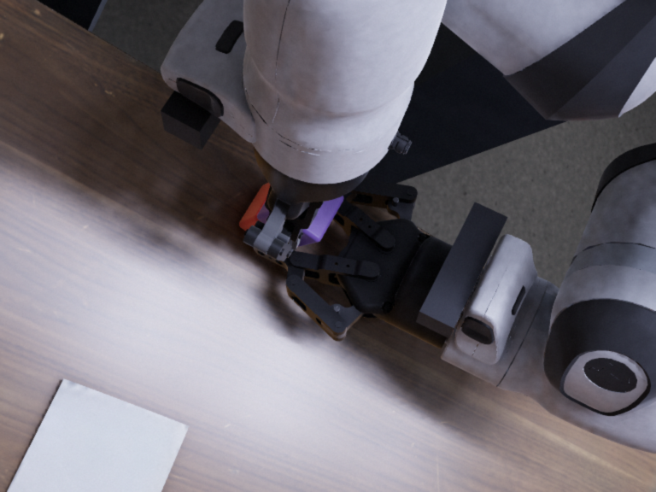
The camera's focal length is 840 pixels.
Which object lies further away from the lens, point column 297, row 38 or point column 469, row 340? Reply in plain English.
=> Of point column 297, row 38 and point column 469, row 340, the more remote from the camera is point column 469, row 340.
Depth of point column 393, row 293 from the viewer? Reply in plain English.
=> Measured from the camera, point column 393, row 293 is 0.628m away.
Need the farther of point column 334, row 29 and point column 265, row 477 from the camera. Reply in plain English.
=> Seen from the camera, of point column 334, row 29 and point column 265, row 477 the further one is point column 265, row 477.
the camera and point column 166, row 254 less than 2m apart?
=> Yes
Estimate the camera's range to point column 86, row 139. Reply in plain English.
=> From the lens, point column 86, row 139 is about 0.630m away.
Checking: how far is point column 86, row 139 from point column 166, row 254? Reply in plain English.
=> distance from point column 86, row 139 to point column 166, row 254 is roughly 0.105m
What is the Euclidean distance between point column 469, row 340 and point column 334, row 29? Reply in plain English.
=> Point column 469, row 340 and point column 334, row 29 are 0.321m apart.
